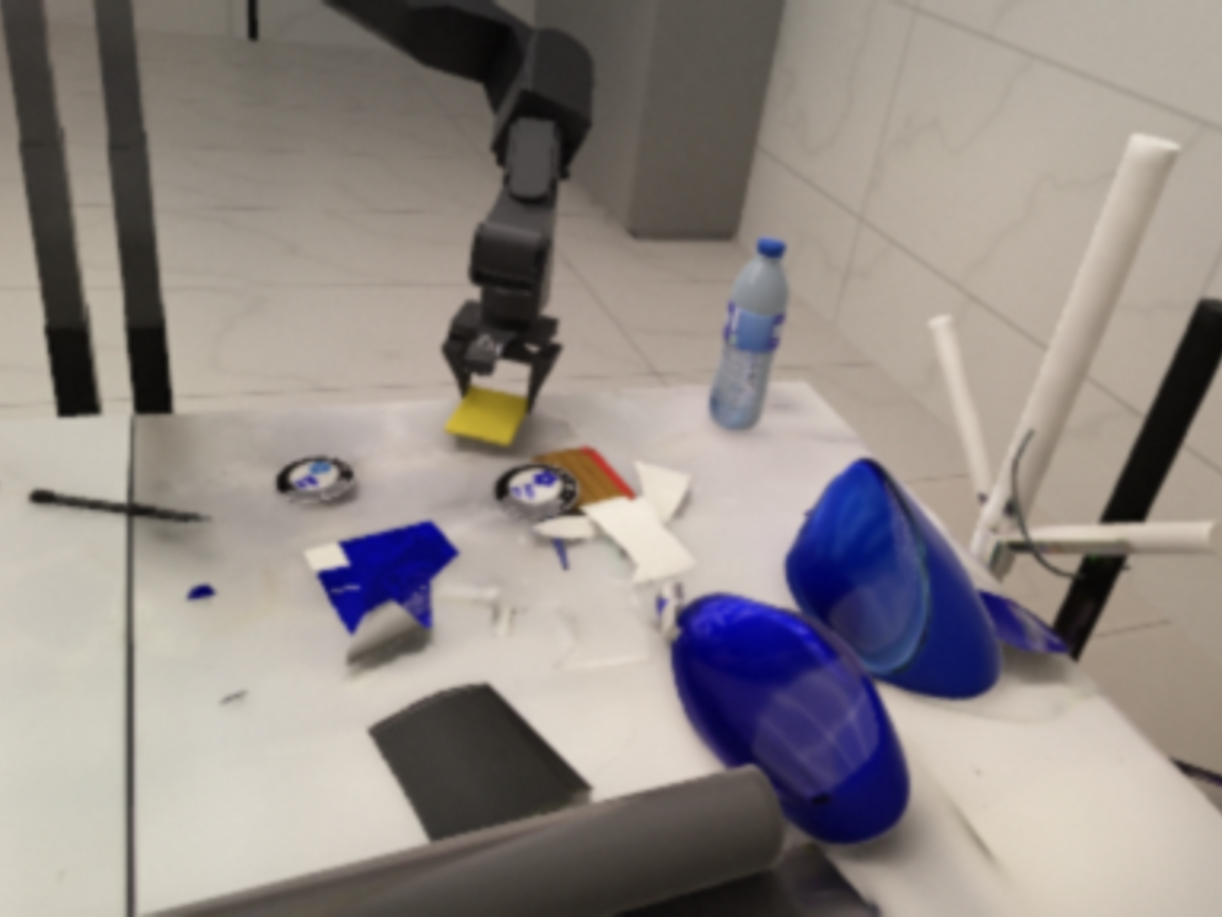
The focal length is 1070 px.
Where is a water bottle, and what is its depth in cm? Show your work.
Pixel: (758, 284)
Opposite edges: (730, 429), (768, 258)
Size in the image = sqrt((768 - 730)^2 + (429 - 258)^2) = 175 px
Actual size ≈ 20.1 cm
Distance from the camera = focal length * actual size / size in the image = 1070 * 20.1 / 175 = 122.9 cm
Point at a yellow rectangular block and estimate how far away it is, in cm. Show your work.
Pixel: (482, 421)
Opposite edges: (455, 408), (521, 422)
Size in the image = sqrt((521 - 455)^2 + (422 - 408)^2) = 67 px
Actual size ≈ 7.2 cm
Distance from the camera = focal length * actual size / size in the image = 1070 * 7.2 / 67 = 115.0 cm
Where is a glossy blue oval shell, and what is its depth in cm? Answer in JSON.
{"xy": [765, 689], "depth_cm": 81.0}
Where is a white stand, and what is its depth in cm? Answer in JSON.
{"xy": [1061, 364], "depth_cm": 104.4}
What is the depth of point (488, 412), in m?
1.145
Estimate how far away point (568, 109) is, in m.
1.179
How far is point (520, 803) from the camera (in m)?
0.723
